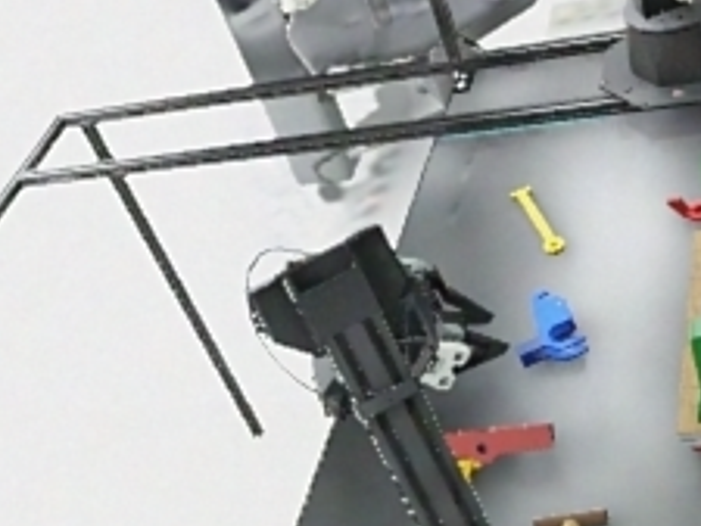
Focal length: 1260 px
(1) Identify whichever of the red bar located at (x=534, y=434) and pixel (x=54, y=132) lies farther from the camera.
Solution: pixel (x=54, y=132)
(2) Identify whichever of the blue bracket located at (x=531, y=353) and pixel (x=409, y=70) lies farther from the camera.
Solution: pixel (x=409, y=70)
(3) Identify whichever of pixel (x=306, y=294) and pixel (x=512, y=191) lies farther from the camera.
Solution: pixel (x=512, y=191)
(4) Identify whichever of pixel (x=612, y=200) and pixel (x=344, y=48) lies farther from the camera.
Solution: pixel (x=344, y=48)
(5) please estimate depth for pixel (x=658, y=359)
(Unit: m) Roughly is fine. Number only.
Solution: 1.2
